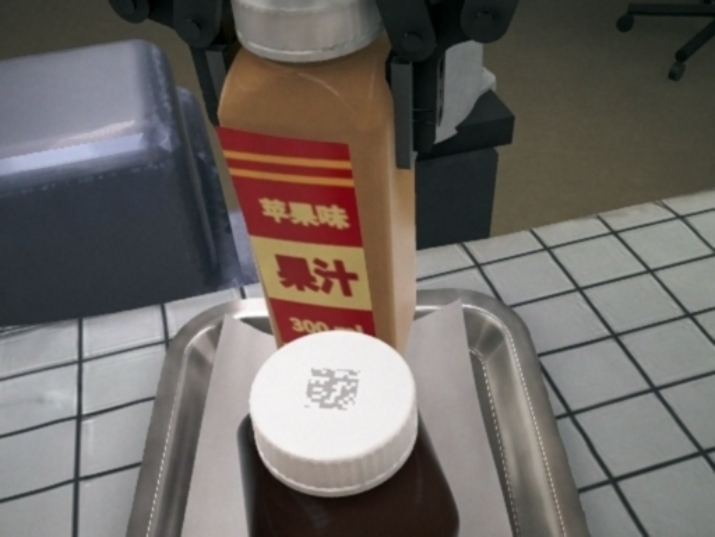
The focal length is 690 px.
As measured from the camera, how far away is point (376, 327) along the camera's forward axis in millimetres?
244

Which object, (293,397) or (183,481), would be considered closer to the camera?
(293,397)

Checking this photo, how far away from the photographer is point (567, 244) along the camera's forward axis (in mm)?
435

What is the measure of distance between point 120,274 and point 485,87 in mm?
331

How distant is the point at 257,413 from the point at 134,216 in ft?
1.344

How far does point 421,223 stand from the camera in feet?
1.786

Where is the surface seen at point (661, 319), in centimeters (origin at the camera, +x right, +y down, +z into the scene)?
(17.0, 2.8, 38.4)

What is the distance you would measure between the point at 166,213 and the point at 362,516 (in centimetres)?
42.1

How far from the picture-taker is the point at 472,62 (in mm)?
510

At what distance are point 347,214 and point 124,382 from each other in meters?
0.217

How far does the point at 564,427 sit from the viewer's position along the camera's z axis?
1.098 ft

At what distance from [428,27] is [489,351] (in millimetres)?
224

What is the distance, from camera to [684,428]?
33.1cm

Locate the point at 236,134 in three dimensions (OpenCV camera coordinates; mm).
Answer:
(-34, -38, 194)

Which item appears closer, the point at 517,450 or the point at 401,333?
the point at 401,333

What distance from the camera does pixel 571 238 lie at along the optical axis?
0.438m

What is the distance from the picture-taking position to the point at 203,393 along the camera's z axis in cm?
35.1

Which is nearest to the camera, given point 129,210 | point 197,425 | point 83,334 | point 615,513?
point 615,513

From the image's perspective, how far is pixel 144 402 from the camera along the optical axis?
14.10 inches

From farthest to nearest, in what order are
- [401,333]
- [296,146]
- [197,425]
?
[197,425], [401,333], [296,146]

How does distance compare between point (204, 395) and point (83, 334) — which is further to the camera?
point (83, 334)

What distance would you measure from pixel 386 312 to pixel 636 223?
0.273 metres

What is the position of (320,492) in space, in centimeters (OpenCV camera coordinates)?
(-0.8, 5.1, 15.6)
